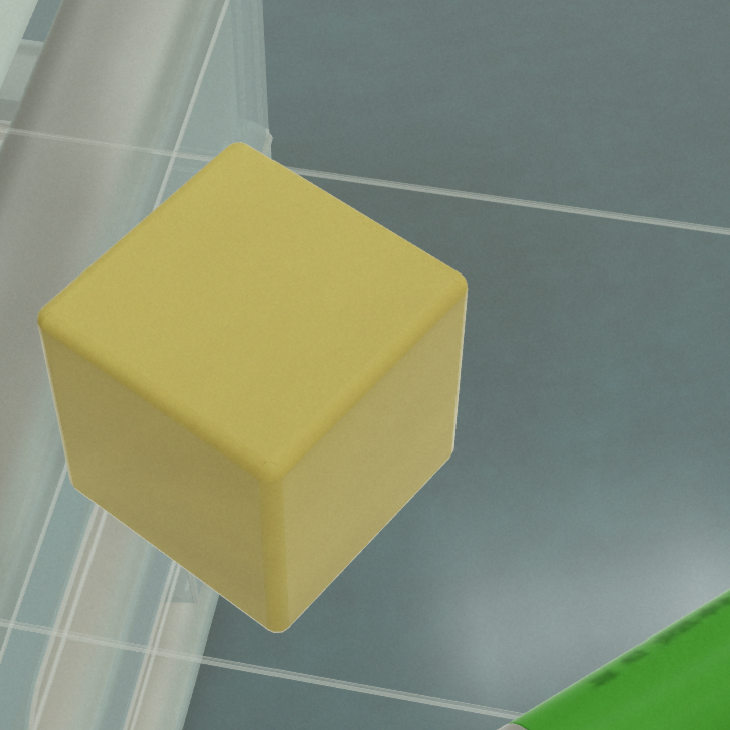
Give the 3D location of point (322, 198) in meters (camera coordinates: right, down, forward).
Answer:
(-0.005, -0.018, 0.207)

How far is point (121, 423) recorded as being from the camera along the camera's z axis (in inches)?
7.90

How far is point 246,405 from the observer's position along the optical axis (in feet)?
0.625

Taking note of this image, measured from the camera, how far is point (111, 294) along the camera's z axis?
0.199m

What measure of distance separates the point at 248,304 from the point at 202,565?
0.032 meters

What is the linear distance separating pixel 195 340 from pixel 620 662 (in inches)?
2.16

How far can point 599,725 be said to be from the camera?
0.189 meters

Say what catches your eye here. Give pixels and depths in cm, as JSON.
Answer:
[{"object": "green tube", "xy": [670, 726], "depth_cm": 19.0}, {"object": "yellow cube", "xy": [246, 419], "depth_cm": 18.9}]

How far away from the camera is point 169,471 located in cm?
20.0

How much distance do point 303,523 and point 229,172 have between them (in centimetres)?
4.0

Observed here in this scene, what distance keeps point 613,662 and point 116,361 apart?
2.36 inches

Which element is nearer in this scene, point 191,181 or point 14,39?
point 14,39

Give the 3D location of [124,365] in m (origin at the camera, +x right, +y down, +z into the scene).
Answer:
(-0.025, 0.000, 0.193)

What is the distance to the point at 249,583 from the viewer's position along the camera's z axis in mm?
206

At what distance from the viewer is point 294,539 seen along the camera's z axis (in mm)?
199

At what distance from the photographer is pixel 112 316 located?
7.76 inches
